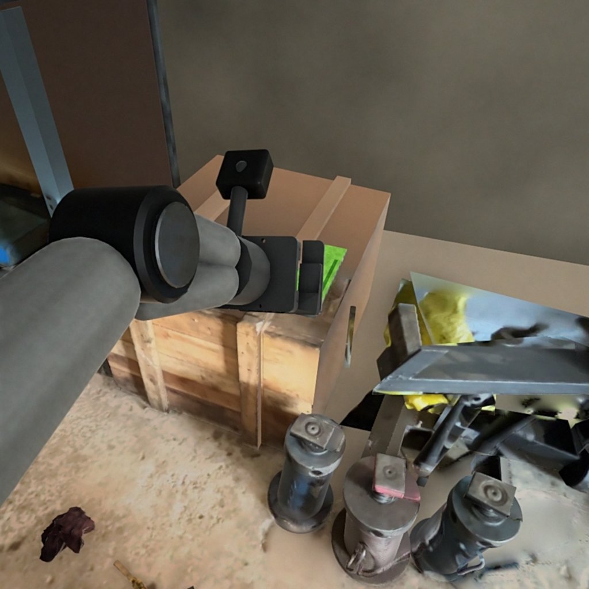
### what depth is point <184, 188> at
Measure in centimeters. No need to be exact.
119 centimeters.

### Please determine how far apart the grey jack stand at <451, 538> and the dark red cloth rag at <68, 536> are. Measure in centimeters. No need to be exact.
71 centimeters.

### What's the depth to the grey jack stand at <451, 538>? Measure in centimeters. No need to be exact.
79 centimeters.

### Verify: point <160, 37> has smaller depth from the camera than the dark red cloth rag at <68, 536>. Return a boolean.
False

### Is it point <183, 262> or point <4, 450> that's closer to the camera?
Point <4, 450>.

